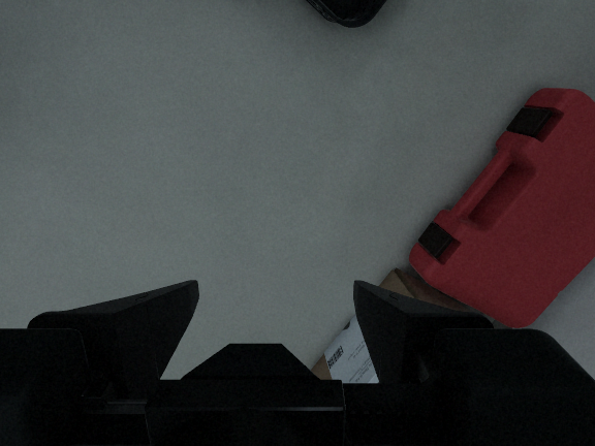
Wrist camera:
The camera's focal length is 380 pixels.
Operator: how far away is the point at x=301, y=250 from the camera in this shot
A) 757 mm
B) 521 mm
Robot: B
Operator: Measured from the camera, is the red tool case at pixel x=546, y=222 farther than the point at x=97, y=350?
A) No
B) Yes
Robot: B
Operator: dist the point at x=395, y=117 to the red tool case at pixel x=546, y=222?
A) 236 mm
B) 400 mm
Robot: A
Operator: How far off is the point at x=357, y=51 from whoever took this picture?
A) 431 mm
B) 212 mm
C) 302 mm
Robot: A
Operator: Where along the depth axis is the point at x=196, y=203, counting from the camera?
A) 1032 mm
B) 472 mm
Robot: B
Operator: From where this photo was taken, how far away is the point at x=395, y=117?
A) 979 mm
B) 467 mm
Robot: B
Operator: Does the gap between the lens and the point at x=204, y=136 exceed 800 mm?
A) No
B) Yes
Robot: A
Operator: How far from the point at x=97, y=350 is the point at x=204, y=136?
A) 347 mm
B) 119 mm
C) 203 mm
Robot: A
